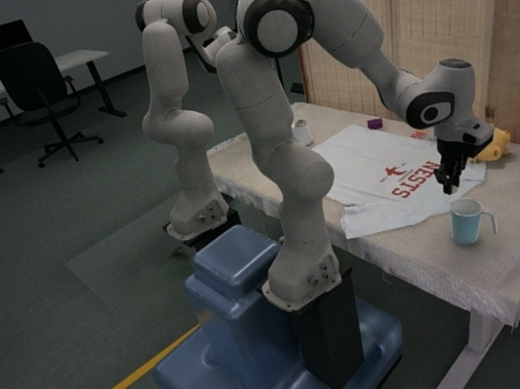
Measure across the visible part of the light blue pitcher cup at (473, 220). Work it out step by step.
Actual span ≈ 11.3 cm
Opposite edges: (472, 198), (475, 240)
Span in the image = sqrt((475 - 472)^2 + (240 - 198)^2) = 42 px
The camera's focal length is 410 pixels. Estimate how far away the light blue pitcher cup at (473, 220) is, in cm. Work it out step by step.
Distance = focal length * actual span / span in the image = 410 * 11.3 / 42 = 110.3 cm
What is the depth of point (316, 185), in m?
0.852
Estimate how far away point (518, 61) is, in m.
1.434
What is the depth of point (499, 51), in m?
1.409
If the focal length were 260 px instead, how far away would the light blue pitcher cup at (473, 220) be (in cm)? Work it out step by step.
Distance = focal length * actual span / span in the image = 260 * 11.3 / 42 = 70.0 cm
